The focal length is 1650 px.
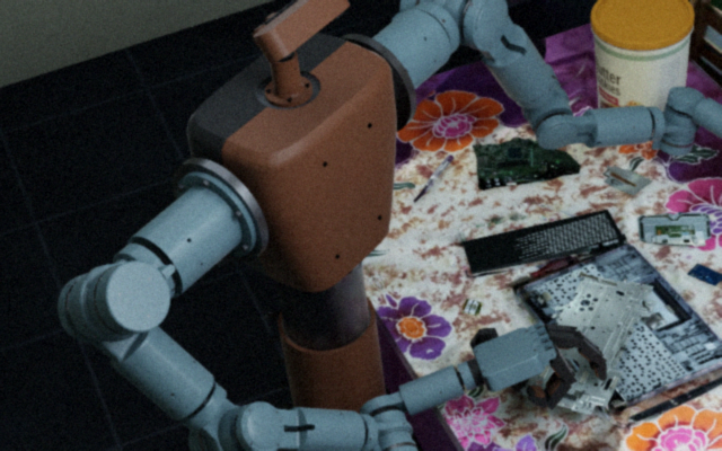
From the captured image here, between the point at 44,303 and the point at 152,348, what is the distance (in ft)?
5.957

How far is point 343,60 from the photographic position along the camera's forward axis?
237.9cm

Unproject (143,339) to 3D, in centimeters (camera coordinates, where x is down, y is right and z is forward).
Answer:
(15.5, -29.4, 223.3)

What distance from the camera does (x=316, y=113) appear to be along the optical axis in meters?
2.293

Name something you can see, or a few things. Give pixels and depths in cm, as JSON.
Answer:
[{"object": "dark blue rectangular slab", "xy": [711, 276], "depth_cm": 271.7}, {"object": "black laptop battery", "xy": [491, 253], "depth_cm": 280.7}, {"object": "silver touchpad bracket", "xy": [666, 224], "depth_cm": 282.3}, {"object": "silver metal plate", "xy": [625, 182], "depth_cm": 291.3}, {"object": "green motherboard", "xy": [540, 167], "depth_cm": 296.7}, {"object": "grey keyboard assembly", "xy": [653, 353], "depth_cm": 257.3}]

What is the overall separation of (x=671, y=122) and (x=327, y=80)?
75.6 cm

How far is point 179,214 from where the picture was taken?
7.325 ft

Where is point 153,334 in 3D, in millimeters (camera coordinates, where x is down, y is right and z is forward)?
(148, -281, 2244)

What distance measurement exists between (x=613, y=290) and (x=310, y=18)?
76.8cm

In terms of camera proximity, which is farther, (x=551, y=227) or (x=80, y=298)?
(x=551, y=227)

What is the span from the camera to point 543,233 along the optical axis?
9.267 ft

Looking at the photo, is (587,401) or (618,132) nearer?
(587,401)

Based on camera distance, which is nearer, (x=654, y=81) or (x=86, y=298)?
(x=86, y=298)

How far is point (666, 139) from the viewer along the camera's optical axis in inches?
112.35

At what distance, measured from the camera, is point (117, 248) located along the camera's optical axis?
4111mm

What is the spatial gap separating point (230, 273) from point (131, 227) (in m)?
0.331

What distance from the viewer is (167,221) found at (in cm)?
222.4

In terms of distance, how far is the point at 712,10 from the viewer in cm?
312.4
